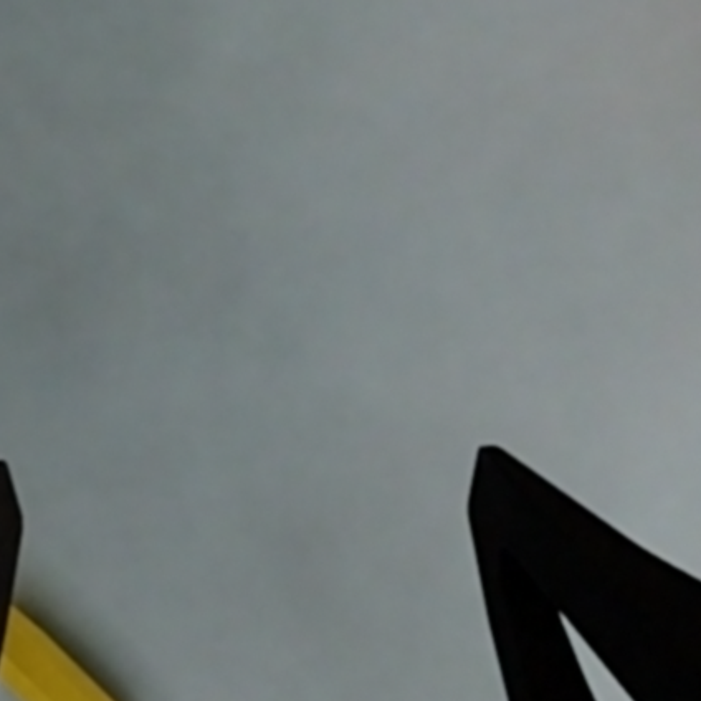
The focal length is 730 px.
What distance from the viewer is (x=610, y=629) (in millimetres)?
75

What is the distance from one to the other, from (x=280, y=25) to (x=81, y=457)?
0.462ft

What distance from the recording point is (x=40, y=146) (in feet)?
0.642

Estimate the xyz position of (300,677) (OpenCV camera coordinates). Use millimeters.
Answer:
(-20, 115, 258)

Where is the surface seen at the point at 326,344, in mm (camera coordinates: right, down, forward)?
(-9, -2, 227)

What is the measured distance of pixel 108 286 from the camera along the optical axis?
0.209 metres

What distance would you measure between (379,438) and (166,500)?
0.235 feet

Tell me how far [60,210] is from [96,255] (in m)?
0.016

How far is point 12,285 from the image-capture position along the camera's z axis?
20.4cm

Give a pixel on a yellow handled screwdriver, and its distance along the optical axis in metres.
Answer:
(68, 695), 0.226 metres

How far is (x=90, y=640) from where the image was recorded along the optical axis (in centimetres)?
23.9

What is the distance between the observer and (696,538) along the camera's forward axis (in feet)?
0.891

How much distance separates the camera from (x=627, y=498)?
262mm

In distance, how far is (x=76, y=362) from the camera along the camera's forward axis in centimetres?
21.3
